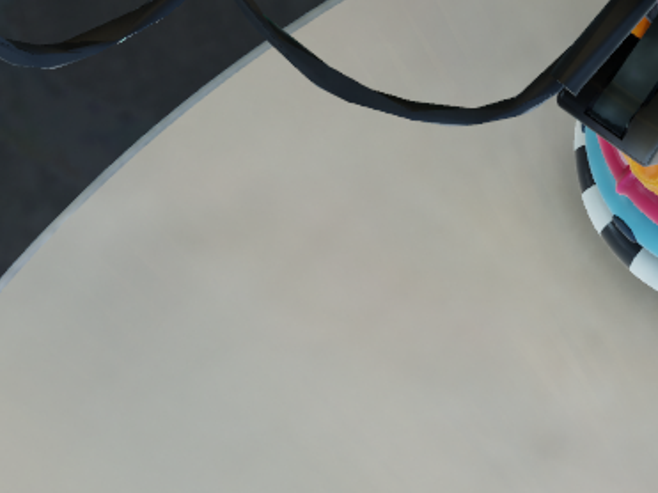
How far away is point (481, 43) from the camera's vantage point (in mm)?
1042

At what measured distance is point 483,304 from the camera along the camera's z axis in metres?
1.024

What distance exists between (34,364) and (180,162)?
0.081 metres

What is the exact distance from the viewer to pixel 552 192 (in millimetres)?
1029

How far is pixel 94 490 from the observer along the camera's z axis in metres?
1.025

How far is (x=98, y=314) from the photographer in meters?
1.036

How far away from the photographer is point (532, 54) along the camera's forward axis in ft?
3.409

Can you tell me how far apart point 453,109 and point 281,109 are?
0.355 metres

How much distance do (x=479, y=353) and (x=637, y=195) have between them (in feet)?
0.346

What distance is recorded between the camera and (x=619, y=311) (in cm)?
101.9

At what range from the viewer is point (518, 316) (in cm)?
102.2

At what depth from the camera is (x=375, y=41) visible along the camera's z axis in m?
1.045

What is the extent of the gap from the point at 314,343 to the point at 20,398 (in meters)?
0.097

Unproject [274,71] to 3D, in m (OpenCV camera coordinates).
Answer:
(-0.018, -0.057, 1.047)

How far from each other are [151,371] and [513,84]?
150 mm

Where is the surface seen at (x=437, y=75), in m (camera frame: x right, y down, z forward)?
(0.035, -0.056, 1.041)

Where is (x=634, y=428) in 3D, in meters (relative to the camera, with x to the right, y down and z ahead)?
(0.096, 0.057, 1.011)
